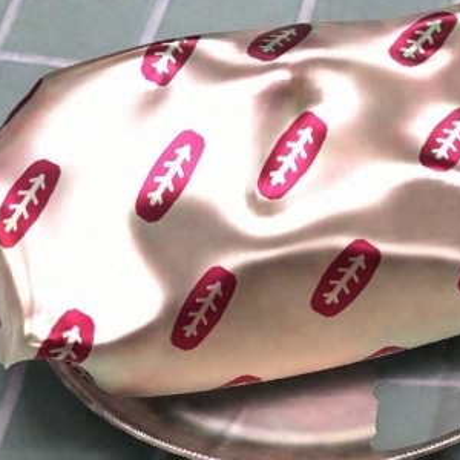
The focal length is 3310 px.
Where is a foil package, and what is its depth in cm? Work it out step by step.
Pixel: (157, 262)
Opposite edges: (267, 27), (328, 367)
Apparent size = √((328 − 267)² + (367 − 27)²) = 345 px
True size ≈ 8.0 cm
Depth = focal length × true size ÷ apparent size = 3310 × 8.0 ÷ 345 = 76.8 cm
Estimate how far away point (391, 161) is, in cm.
75.2
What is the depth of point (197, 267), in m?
0.746
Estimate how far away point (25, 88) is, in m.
0.855
